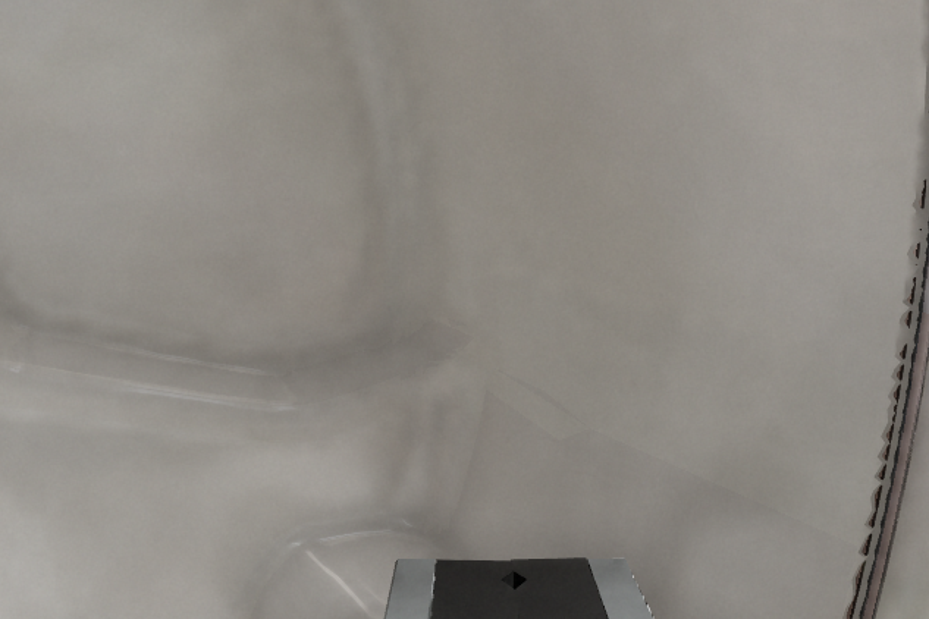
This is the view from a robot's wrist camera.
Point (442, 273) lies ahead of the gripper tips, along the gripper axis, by 42 mm.
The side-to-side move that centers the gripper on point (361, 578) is 22 mm to the left.
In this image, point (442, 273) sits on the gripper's left.
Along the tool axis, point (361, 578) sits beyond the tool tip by 16 mm.
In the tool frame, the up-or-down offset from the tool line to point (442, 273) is 41 mm up.
